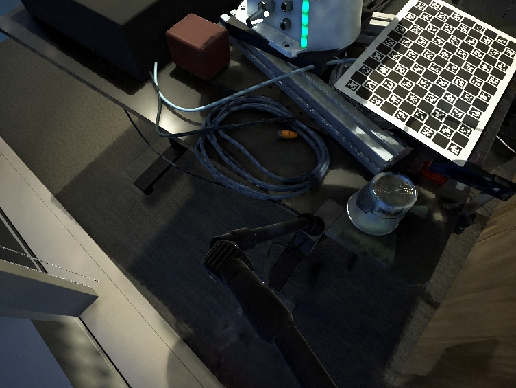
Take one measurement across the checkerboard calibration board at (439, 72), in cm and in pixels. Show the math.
Real span ≈ 20.1 cm
Edge pixels: (379, 34), (495, 107)
Apparent span = √((495 − 379)² + (107 − 34)²) = 137 px
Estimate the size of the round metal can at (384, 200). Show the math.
Real span ≈ 9.2 cm
Edge pixels: (357, 228), (408, 177)
Apparent span = √((408 − 357)² + (228 − 177)²) = 72 px
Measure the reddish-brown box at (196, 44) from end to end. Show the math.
Real span ≈ 12.1 cm
Edge pixels: (169, 29), (228, 61)
Apparent span = √((228 − 169)² + (61 − 29)²) = 67 px
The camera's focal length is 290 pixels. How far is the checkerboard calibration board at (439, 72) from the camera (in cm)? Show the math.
Distance = focal length × real span ÷ apparent span = 290 × 20.1 ÷ 137 = 42.5 cm
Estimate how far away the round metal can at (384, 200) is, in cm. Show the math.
Distance = focal length × real span ÷ apparent span = 290 × 9.2 ÷ 72 = 37.1 cm
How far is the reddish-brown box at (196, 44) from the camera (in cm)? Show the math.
Distance = focal length × real span ÷ apparent span = 290 × 12.1 ÷ 67 = 52.4 cm
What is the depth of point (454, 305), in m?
0.958
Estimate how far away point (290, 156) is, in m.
0.469
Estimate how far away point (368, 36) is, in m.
0.551
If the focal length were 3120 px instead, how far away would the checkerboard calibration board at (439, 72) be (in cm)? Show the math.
Distance = focal length × real span ÷ apparent span = 3120 × 20.1 ÷ 137 = 457.8 cm
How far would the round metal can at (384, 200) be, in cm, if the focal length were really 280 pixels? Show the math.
Distance = focal length × real span ÷ apparent span = 280 × 9.2 ÷ 72 = 35.8 cm
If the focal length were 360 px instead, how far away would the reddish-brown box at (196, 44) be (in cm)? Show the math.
Distance = focal length × real span ÷ apparent span = 360 × 12.1 ÷ 67 = 65.0 cm
